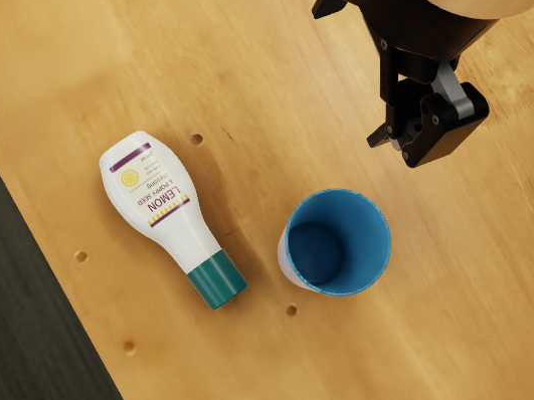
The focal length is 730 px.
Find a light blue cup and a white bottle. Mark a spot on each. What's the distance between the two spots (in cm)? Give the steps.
Light blue cup: pixel (320, 251), depth ≈ 59.3 cm
White bottle: pixel (155, 180), depth ≈ 55.1 cm
Gap in the image plane ≈ 14.1 cm
Depth gap = 59.3 - 55.1 = 4.2 cm
Distance = √(gap in the image plane² + depth gap²) = √(14.1² + 4.2²) = 14.7 cm
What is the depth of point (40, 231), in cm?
57.3
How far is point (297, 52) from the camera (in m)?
0.608
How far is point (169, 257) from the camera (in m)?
0.582
